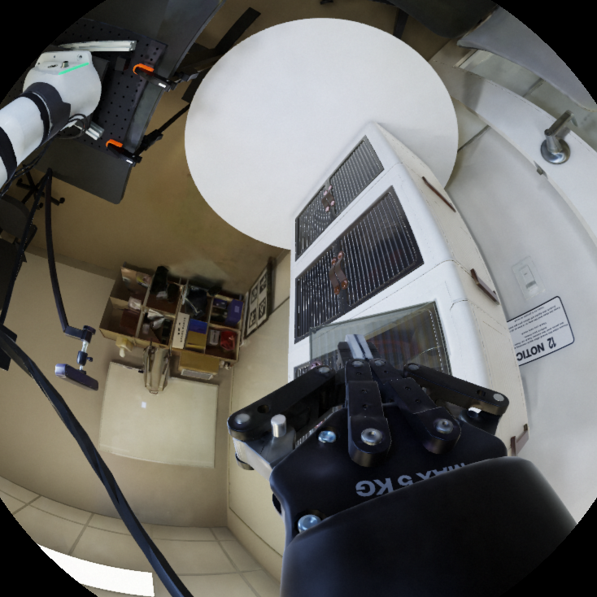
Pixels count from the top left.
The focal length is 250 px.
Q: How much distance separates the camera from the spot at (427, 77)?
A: It's 413 millimetres away.
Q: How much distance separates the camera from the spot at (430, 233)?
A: It's 330 millimetres away.
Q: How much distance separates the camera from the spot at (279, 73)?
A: It's 449 millimetres away.
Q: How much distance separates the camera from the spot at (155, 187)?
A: It's 1480 millimetres away.
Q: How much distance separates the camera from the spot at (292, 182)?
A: It's 775 millimetres away.
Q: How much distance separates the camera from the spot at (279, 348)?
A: It's 1683 millimetres away.
